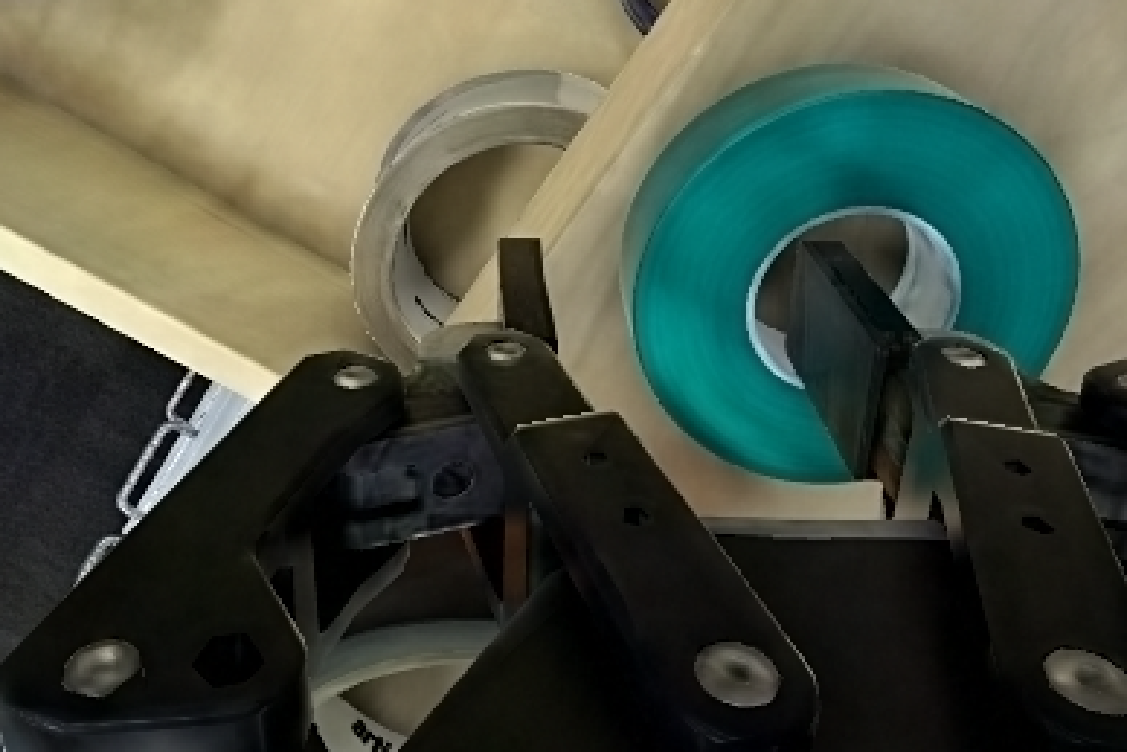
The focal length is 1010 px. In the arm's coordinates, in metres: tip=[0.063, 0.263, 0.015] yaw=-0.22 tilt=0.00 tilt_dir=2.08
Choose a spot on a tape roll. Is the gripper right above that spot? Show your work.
Tape roll: pixel (564, 97)
Where the gripper would land: (654, 253)
Gap right in the image ≈ -0.009 m
Gap up in the image ≈ -0.001 m
Image right, in the arm's axes = (cos(yaw), sin(yaw)) = (cos(-0.22), sin(-0.22)) = (0.976, -0.218)
Image up, in the arm's axes = (-sin(yaw), cos(yaw)) = (0.218, 0.976)
Move = gap right · image right + gap up · image up = -0.009 · (0.976, -0.218) + (-0.001) · (0.218, 0.976) = (-0.009, 0.001) m
Goal = tip + move = (0.063, 0.263) + (-0.009, 0.001) = (0.054, 0.264) m
Length of the move = √((-0.009)² + 0.001²) = 0.009 m
Lined up (within 0.02 m)? 0.009 < 0.02, so yes
